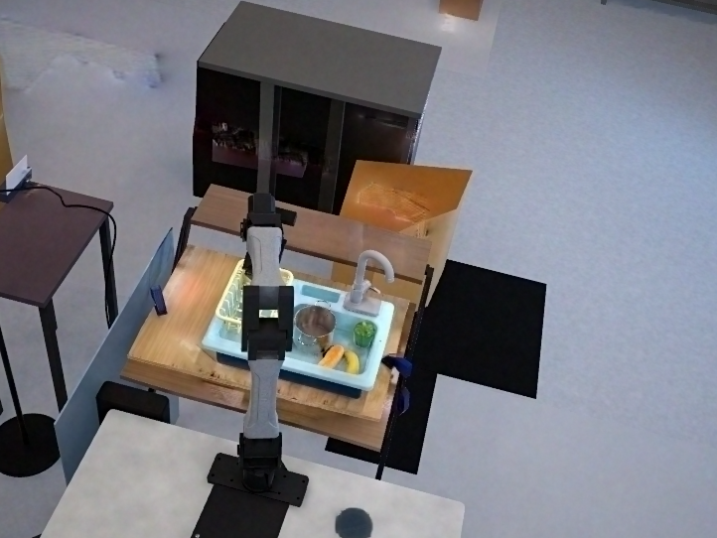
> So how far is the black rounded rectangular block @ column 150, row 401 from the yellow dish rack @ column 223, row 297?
~0.27 metres.
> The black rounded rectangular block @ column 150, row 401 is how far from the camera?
~1.84 metres.
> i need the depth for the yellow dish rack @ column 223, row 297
~1.87 metres.
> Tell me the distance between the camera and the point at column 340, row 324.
~1.99 metres.
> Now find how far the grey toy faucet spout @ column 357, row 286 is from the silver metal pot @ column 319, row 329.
~0.14 metres.
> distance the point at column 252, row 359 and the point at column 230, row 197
~0.76 metres.
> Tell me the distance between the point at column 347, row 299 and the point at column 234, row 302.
~0.26 metres.
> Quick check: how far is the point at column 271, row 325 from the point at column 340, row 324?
~0.47 metres.
